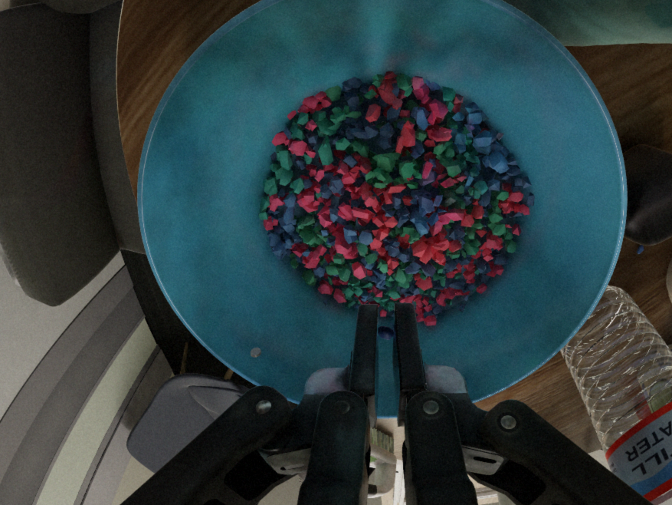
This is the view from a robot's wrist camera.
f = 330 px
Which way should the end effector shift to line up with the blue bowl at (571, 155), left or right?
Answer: The blue bowl at (571, 155)? right.
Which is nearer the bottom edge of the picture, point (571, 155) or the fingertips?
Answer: The fingertips are closer to the bottom edge than point (571, 155).
